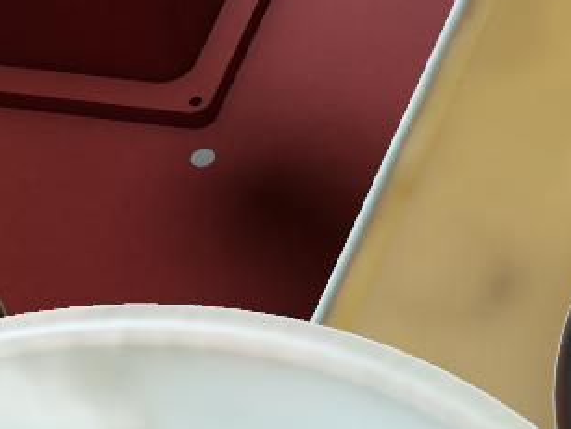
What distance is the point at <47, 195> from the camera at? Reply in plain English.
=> That's 1.25 m.
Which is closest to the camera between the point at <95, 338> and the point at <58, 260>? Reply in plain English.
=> The point at <95, 338> is in front.
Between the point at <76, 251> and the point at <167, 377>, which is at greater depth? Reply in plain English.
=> The point at <76, 251>, I'd say.
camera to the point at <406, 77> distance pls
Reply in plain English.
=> It's roughly 1.25 m from the lens.
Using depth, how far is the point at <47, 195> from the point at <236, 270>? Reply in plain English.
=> That's roughly 0.11 m.
